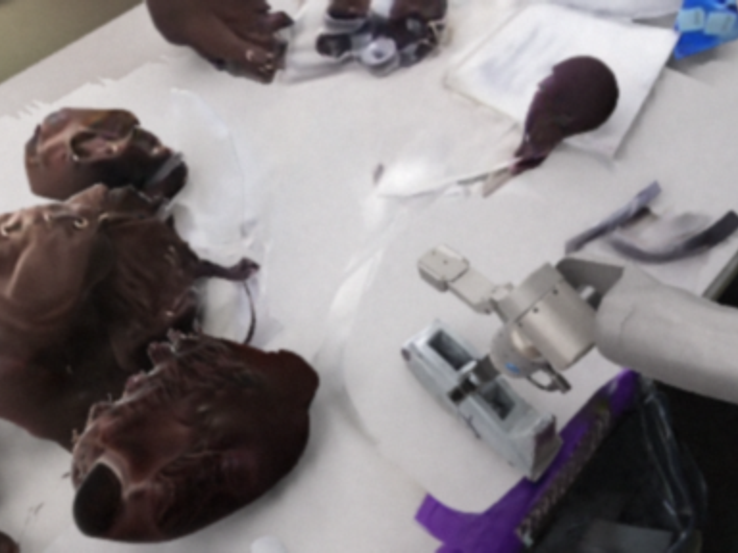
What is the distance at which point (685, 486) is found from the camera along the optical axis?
70.9 centimetres

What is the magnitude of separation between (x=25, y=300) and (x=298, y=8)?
41.20 inches

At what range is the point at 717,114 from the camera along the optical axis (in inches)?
40.61

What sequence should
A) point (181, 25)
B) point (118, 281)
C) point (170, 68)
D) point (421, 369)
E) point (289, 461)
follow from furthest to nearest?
point (170, 68) → point (181, 25) → point (118, 281) → point (421, 369) → point (289, 461)

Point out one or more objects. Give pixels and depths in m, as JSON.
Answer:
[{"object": "grey tape dispenser", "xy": [510, 436], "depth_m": 0.712}, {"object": "brown fringed bag", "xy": [198, 390], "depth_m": 0.771}]

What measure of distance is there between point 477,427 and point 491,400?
0.140 ft

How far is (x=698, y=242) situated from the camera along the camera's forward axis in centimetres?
87.5

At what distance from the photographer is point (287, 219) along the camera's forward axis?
1081 millimetres

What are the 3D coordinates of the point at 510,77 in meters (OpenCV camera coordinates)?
(0.289, -0.406, 1.167)

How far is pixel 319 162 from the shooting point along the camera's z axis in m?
1.16

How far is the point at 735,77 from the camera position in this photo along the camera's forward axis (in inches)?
43.54

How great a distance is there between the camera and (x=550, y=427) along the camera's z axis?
2.240 ft

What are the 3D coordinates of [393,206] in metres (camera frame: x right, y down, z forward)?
(0.045, -0.128, 1.054)

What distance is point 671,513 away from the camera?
80.2 centimetres

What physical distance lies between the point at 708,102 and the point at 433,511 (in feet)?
2.94

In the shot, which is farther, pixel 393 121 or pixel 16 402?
pixel 393 121

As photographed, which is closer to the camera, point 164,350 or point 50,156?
point 164,350

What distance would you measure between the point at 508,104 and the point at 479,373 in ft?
2.18
